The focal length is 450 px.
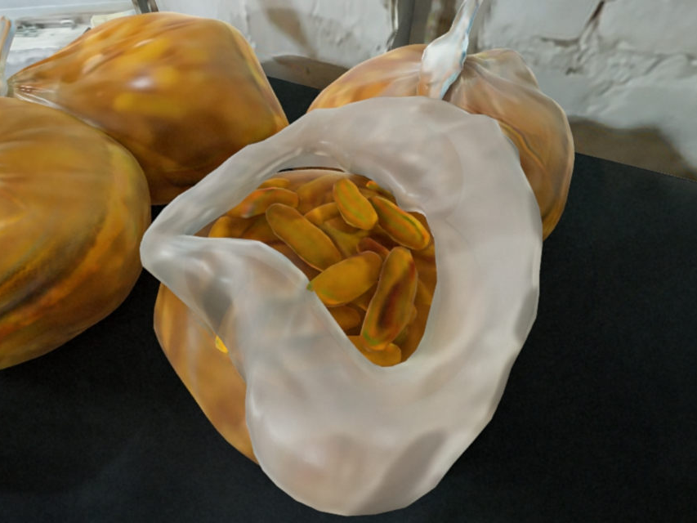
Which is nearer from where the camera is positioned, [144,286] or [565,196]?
[565,196]

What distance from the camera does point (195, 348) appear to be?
0.604ft

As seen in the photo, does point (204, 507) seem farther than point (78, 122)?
No

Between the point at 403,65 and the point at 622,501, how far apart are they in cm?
24.4

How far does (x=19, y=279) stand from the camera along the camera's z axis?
0.593ft

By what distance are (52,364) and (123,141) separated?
0.438 feet

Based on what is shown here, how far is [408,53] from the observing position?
0.26 meters

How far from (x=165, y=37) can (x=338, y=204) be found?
0.17 m

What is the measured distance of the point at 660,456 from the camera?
22.7 cm

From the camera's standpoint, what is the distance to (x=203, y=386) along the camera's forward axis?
18.3 centimetres

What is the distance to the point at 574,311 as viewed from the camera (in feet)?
0.90

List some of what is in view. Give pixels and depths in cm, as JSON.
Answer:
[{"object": "corn stick", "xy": [322, 252], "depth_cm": 17.3}]

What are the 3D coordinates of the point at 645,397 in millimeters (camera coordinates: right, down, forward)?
(158, 72, 244)

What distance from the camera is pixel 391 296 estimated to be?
156mm

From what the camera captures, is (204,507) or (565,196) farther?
(565,196)

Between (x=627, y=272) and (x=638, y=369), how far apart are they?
68mm

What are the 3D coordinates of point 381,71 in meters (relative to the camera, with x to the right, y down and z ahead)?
(0.018, -0.107, 0.252)

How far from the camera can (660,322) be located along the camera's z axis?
27.2 centimetres
